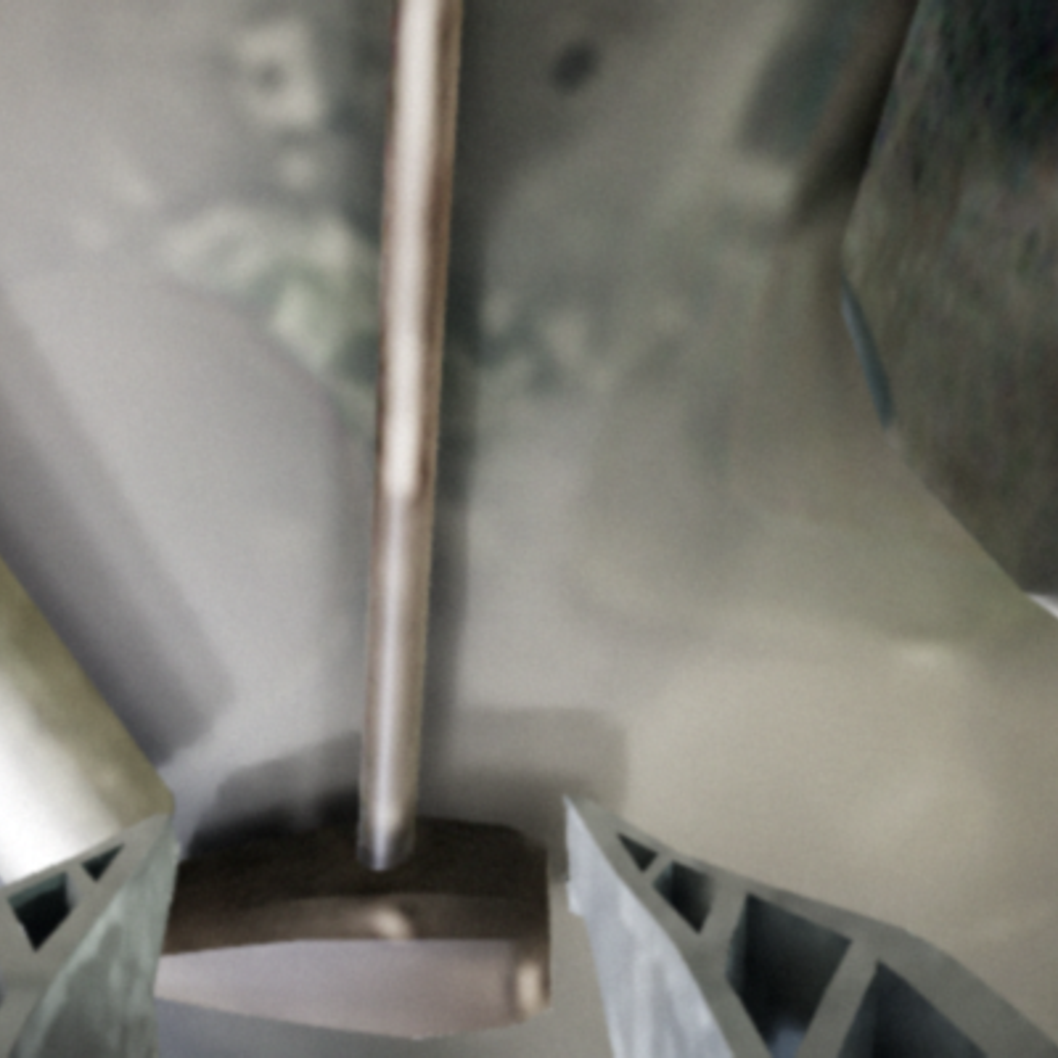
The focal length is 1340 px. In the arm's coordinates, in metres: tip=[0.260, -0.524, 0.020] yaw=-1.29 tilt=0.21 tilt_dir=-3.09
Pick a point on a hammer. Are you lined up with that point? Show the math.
Hammer: at (458, 890)
Where the gripper would land: (390, 656)
Error right in the image ≈ 0.008 m
Error up in the image ≈ -0.030 m
Image right, in the arm's axes = (cos(yaw), sin(yaw)) = (cos(-1.29), sin(-1.29)) = (0.277, -0.961)
Image up, in the arm's axes = (-sin(yaw), cos(yaw)) = (0.961, 0.277)
Move = error right × image right + error up × image up = 0.008 × (0.277, -0.961) + (-0.030) × (0.961, 0.277) = (-0.027, -0.016) m
New position = tip + move = (0.260, -0.524) + (-0.027, -0.016) = (0.233, -0.540) m
Length of the move = √((-0.027)² + (-0.016)²) = 0.031 m
Lined up (within 0.02 m)? 0.031 ≥ 0.02, so no
